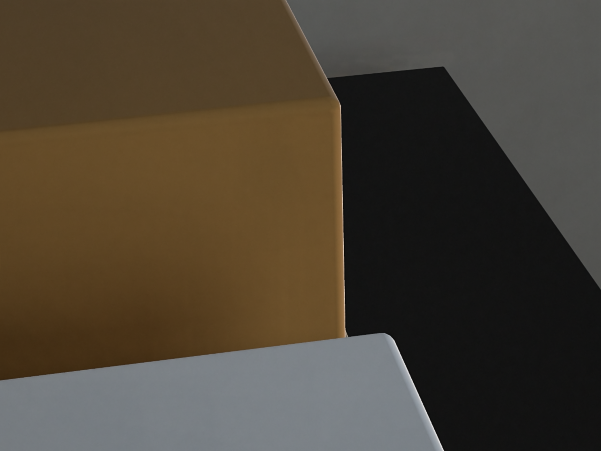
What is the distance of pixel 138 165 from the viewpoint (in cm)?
45.6

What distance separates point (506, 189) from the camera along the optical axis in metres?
2.081

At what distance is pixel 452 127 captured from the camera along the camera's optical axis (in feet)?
7.404

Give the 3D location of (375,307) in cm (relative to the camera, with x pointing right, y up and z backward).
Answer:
(8.6, -9.4, -182.7)

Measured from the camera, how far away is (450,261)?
75.50 inches

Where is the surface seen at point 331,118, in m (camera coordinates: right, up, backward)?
(0.009, 0.031, -0.460)

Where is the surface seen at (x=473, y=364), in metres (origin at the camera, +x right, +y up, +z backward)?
(0.186, -0.149, -1.718)

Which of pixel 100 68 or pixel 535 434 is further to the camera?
pixel 535 434

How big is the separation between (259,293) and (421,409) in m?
0.104

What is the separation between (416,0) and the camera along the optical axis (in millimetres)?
2618

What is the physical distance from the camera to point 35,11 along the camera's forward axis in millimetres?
530

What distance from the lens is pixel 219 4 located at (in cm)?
53.0

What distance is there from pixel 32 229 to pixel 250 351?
3.28 inches

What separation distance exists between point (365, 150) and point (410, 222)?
0.222 m

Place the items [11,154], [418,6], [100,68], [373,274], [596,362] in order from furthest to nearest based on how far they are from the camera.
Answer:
1. [418,6]
2. [373,274]
3. [596,362]
4. [100,68]
5. [11,154]

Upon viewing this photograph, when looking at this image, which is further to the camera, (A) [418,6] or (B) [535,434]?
(A) [418,6]

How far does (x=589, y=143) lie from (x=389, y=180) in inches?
31.27

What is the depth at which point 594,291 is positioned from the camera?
1.846 m

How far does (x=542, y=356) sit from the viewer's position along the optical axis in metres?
1.727

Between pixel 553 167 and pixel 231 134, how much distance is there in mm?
2402

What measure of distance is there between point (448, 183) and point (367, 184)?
0.106 metres

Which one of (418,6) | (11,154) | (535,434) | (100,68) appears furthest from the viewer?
(418,6)
